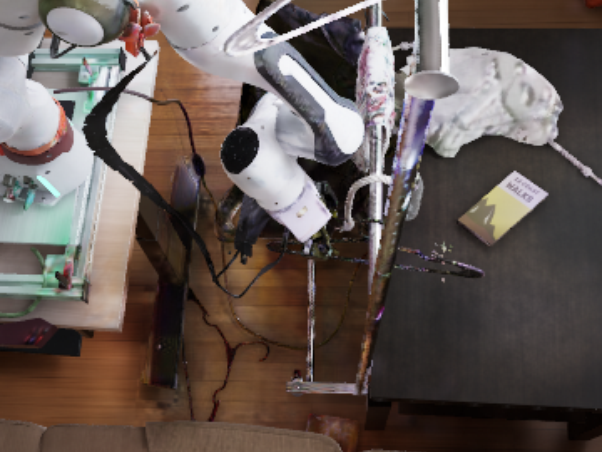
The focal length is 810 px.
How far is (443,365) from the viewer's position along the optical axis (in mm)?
1699

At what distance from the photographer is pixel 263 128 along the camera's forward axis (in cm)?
120.8

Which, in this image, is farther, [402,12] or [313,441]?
[402,12]

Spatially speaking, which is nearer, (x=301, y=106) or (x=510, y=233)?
(x=301, y=106)

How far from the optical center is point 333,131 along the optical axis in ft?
3.859

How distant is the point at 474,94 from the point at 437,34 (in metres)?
1.294

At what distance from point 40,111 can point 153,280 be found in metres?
1.017

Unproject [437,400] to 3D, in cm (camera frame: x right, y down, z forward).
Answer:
(27.8, 35.8, 167.8)

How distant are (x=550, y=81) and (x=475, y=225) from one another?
417mm

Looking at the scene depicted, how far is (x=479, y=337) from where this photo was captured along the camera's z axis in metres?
1.718

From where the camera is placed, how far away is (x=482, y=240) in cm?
178.5

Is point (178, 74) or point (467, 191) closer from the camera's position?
point (467, 191)

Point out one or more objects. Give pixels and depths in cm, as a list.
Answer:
- black hanger (472, 273): 153.6 cm
- clothes rack (420, 104): 66.9 cm
- yellow book (499, 221): 178.6 cm
- white rope (350, 196): 144.4 cm

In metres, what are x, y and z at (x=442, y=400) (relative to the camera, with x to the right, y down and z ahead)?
(0.288, 0.357, 1.675)

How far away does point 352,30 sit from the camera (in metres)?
1.602

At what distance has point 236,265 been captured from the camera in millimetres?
2273

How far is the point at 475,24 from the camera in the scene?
2522mm

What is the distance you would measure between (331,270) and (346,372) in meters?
0.285
